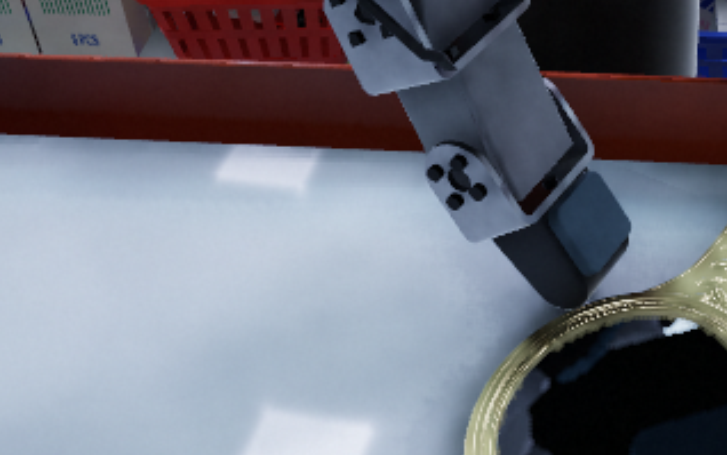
1. Given 16 centimetres, is pixel (707,417) nearer the camera than that? Yes or no?
no
2. What's the camera's distance to pixel (378,286)?
approximately 35.1 centimetres
3. Along the viewing direction, how far away is pixel (314,280)?
approximately 35.6 centimetres
4. What depth does the camera see pixel (193,414) at?
approximately 32.6 centimetres
5. What is the distance between the camera and pixel (113,334)?
approximately 35.0 centimetres
6. Work out how far pixel (558,259) is from the camera's viewpoint.
approximately 31.5 centimetres
7. Estimate the distance from the camera to pixel (321,325).
approximately 34.3 centimetres
8. Work out how far pixel (321,325) is from pixel (558,259).
approximately 6.5 centimetres
